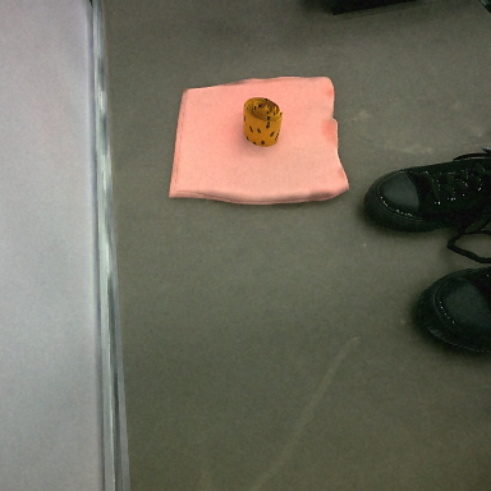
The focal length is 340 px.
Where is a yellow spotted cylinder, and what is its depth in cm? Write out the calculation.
Position in the image: (260, 133)
Endpoints: (262, 97), (262, 147)
Span in pixels = 147 − 97 = 50 px
Actual span ≈ 6.9 cm
Distance = focal length × actual span / span in pixels = 340 × 6.9 / 50 = 46.9 cm
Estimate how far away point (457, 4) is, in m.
0.639
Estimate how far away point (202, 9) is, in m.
0.718
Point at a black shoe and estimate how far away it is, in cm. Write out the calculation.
Position in the image: (472, 303)
Endpoints: (470, 268), (470, 350)
Span in pixels = 350 − 268 = 82 px
Actual span ≈ 9.1 cm
Distance = focal length × actual span / span in pixels = 340 × 9.1 / 82 = 37.7 cm
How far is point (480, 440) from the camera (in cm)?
34.5
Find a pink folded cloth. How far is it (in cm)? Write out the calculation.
Position in the image: (265, 174)
Endpoints: (175, 145), (337, 137)
Span in pixels = √((337 − 175)² + (145 − 137)²) = 162 px
Actual span ≈ 24.7 cm
Distance = focal length × actual span / span in pixels = 340 × 24.7 / 162 = 51.8 cm
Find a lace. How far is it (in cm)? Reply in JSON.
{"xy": [472, 255], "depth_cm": 39.9}
